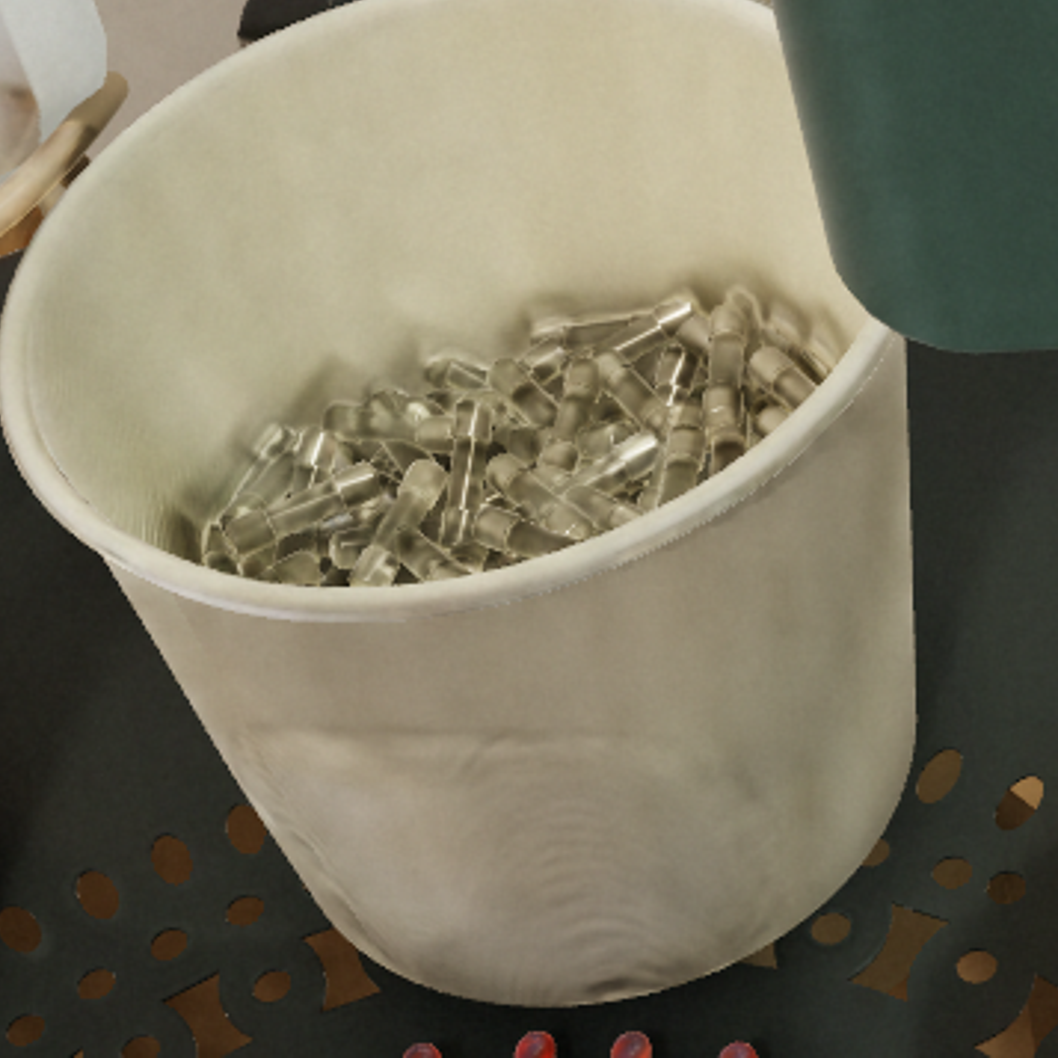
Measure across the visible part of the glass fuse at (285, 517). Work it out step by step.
True size ~ 2.0 cm
Edge pixels: (231, 542), (375, 476)
Size in the image = sqrt((375 - 231)**2 + (542 - 476)**2) = 158 px
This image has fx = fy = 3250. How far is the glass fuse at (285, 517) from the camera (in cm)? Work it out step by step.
Depth = focal length * true size / size in the image = 3250 * 2.0 / 158 = 41.1 cm
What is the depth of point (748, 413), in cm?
42.3
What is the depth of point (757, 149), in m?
0.407
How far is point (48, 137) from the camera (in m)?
0.715
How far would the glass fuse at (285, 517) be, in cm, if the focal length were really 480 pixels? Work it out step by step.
Depth = focal length * true size / size in the image = 480 * 2.0 / 158 = 6.1 cm
